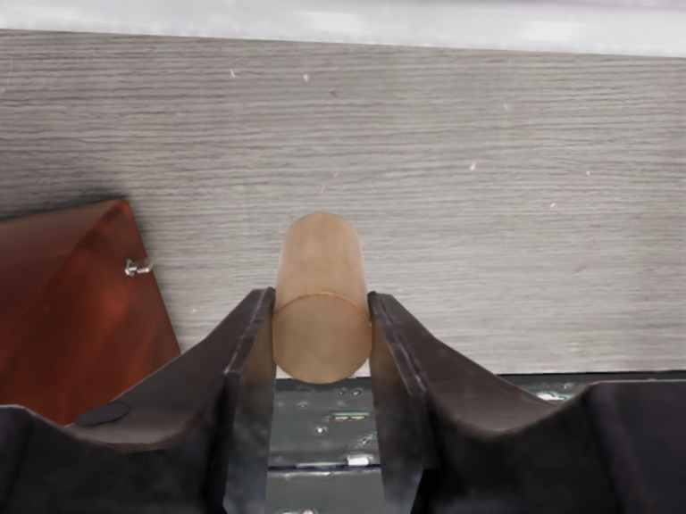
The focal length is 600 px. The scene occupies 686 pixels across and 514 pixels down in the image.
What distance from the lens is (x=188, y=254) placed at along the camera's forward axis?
32.0cm

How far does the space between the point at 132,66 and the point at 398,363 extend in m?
0.238

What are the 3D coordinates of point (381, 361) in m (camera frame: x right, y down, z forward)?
(0.008, 0.020, 0.117)

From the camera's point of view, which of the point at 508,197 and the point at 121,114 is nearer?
the point at 121,114

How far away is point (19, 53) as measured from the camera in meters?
0.275

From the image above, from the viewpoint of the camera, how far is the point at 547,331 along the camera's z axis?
34.9cm

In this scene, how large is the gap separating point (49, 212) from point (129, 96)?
0.239 ft

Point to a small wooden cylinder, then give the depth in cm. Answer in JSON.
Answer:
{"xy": [325, 288], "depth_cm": 13.1}

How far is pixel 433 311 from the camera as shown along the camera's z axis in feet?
1.117

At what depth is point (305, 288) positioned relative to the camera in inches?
5.18

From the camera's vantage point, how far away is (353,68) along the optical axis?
284mm

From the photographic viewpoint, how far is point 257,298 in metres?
0.134

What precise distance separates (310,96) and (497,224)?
0.391 ft

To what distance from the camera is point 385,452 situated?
11.9cm

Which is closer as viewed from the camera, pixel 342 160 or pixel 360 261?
pixel 360 261

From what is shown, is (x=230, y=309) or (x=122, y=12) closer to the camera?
(x=122, y=12)

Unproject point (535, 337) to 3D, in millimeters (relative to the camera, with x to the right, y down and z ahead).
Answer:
(113, 47, 350)

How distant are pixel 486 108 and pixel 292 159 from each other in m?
0.099
